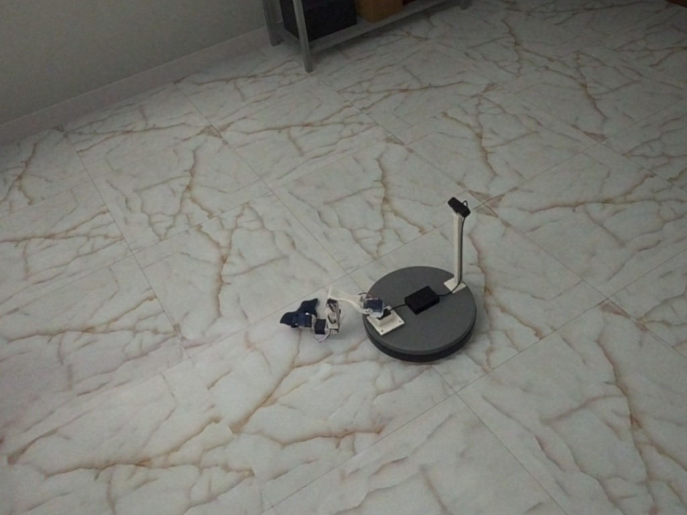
(1) How much further from the camera does the surface at (166, 145) appear to be than the surface at (104, 507)?
A. 2.37 m
B. 1.25 m
Solution: B
(2) Say the depth of the surface at (84, 165).
A. 2.97 m
B. 5.03 m
C. 8.53 m
D. 14.45 m
Solution: A
(3) What's the distance from my viewpoint to the surface at (395, 461)?
A. 1.75 m
B. 3.06 m
Solution: A
(4) What distance is the surface at (412, 68) from the camera at?
A. 1.89 m
B. 3.24 m
Solution: B
(5) Is the camera more than 0.96 m away from the surface at (225, 491)?
A. Yes
B. No
Solution: A
(6) Give the depth of the surface at (345, 65) relative to the camera.
A. 3.34 m
B. 7.22 m
Solution: A
